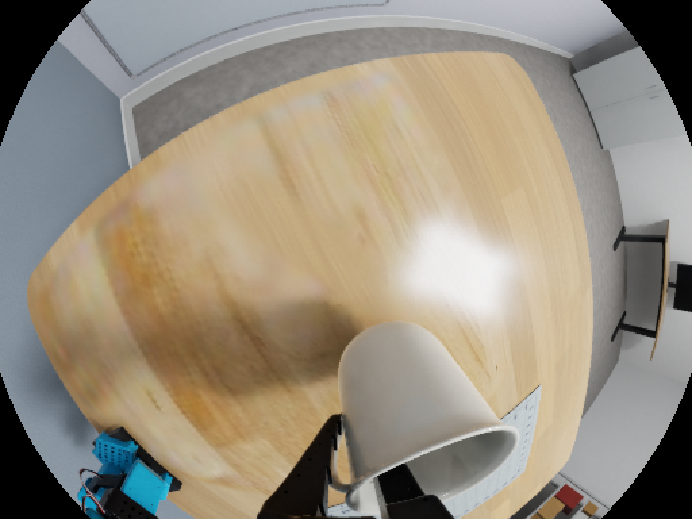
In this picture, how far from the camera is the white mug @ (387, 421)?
8.3 cm.
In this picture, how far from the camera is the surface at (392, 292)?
20.5 cm.
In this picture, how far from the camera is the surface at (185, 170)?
16.1 cm.
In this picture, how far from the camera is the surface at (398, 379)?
10.1 cm.
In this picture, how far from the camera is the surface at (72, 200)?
33.0 cm.
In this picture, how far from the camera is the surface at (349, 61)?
91.0 cm.
